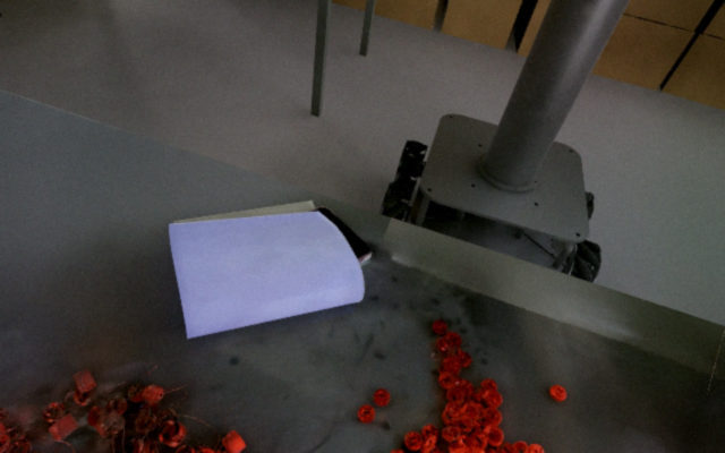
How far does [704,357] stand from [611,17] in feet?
2.65

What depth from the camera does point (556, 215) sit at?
1.25 meters

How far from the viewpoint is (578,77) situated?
105.3cm

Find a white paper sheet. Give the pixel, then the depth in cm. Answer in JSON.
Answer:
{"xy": [298, 275], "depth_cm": 37.8}

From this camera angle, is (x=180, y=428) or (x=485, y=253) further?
(x=485, y=253)

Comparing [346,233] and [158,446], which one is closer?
[158,446]

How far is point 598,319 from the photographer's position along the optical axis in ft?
1.46

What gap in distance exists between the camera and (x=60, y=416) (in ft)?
1.01

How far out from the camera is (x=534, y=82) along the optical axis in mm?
1092

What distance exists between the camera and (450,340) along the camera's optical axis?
39.9cm

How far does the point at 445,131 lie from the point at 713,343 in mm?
1115

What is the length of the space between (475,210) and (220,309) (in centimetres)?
96.9

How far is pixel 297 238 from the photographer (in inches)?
15.95

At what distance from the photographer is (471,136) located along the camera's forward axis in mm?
1473

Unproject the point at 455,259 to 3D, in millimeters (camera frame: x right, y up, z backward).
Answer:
(100, -36, -475)

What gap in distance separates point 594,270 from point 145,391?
1.31m

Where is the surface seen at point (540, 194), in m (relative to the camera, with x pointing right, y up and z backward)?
(0.527, 0.095, -1.307)

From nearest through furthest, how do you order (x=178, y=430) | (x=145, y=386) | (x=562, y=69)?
1. (x=178, y=430)
2. (x=145, y=386)
3. (x=562, y=69)
